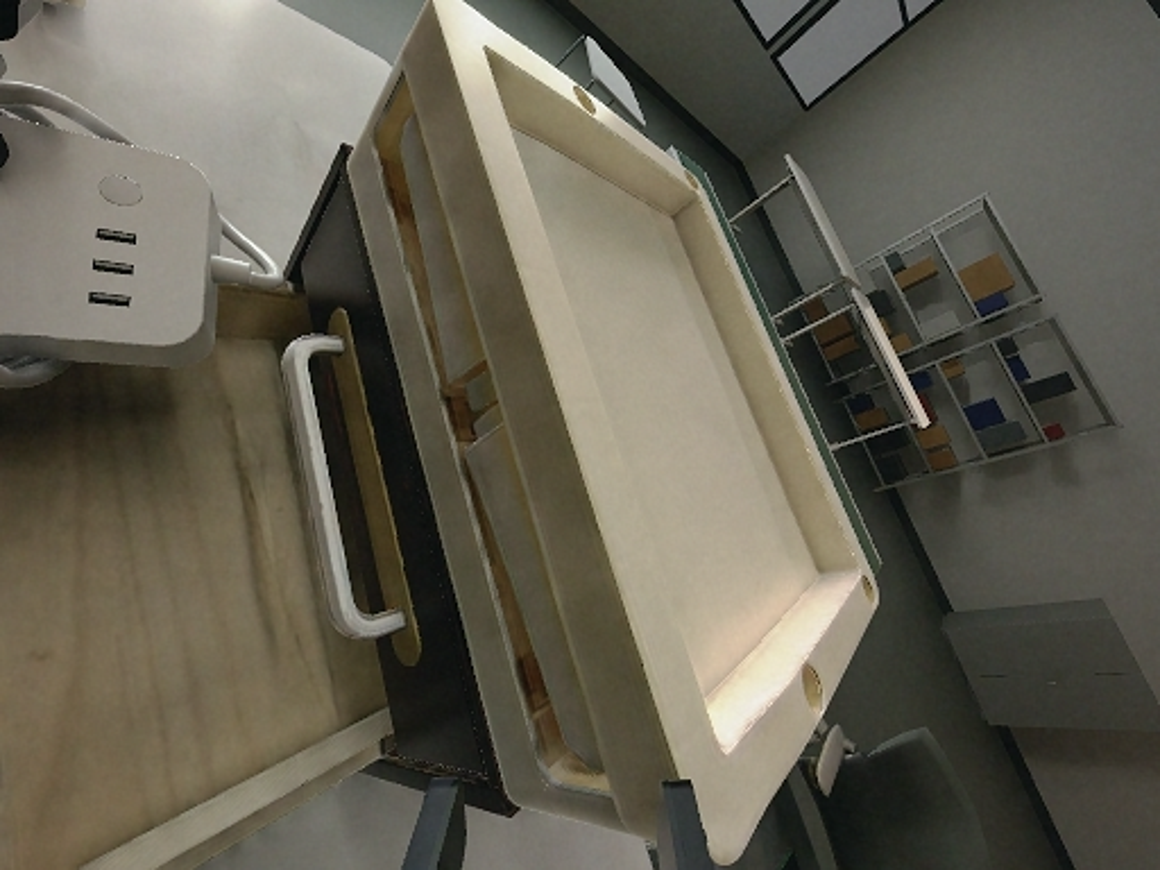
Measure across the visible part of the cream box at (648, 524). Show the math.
Physical span ~ 34.2 cm
Endpoints: (528, 50), (734, 860)
Span in pixels = sqrt((734 - 528)**2 + (860 - 50)**2) = 836 px
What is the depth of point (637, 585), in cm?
14.6
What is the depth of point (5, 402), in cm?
27.0
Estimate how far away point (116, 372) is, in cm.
31.0
